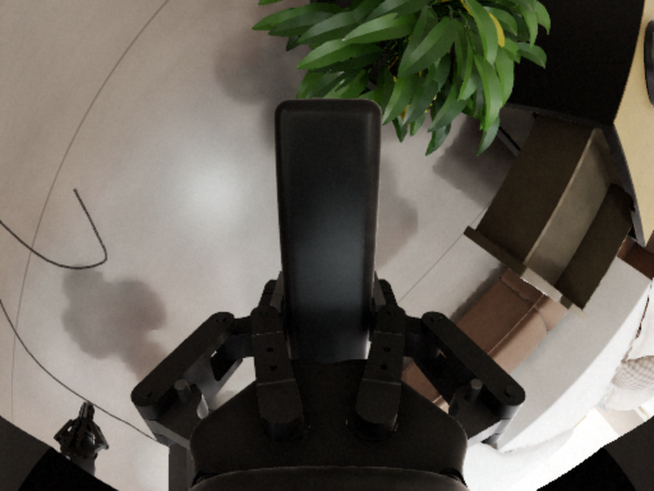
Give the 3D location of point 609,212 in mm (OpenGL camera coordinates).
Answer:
(732, 84, -553)

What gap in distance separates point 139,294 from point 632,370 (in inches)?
73.69

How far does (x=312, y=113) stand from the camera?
3.92 inches

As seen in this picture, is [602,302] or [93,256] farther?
[602,302]

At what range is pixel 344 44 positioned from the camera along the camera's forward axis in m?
0.252

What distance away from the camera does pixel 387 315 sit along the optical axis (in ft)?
0.418

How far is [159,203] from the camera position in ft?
1.731

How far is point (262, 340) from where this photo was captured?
0.344 feet

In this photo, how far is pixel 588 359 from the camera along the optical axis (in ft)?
2.053

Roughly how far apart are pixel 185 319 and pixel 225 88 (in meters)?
0.510

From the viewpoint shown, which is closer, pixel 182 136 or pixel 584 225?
pixel 182 136

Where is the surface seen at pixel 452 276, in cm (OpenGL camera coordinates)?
(36.2, -9.0, -83.0)

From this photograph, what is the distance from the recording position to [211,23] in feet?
1.334

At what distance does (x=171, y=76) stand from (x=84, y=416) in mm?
640

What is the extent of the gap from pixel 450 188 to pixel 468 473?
81.8cm

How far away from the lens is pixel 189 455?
0.631 meters
